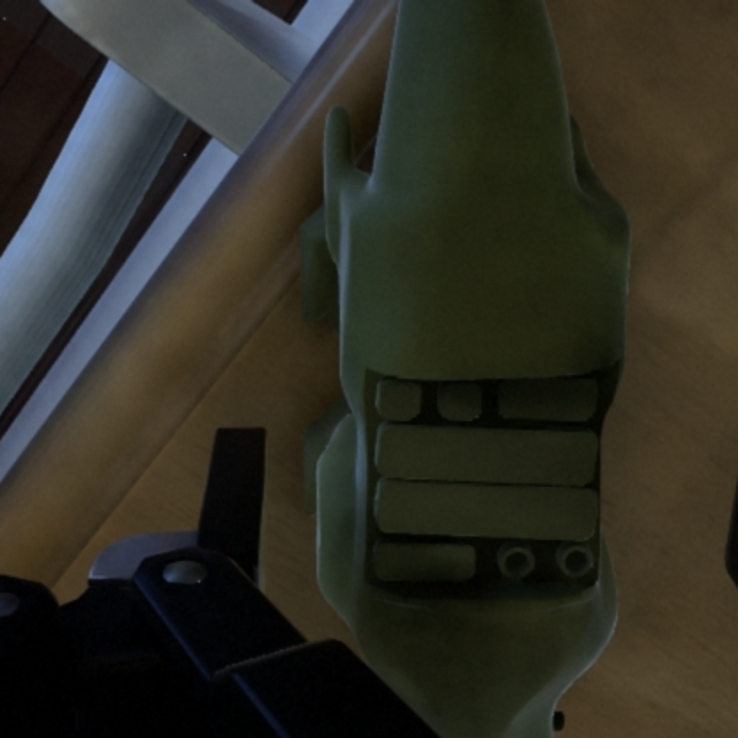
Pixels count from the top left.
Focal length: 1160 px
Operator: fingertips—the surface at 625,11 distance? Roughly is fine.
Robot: approximately 3in
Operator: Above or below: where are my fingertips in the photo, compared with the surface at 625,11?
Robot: below
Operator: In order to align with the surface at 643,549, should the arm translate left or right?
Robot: right
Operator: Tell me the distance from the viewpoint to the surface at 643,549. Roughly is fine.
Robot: approximately 9in
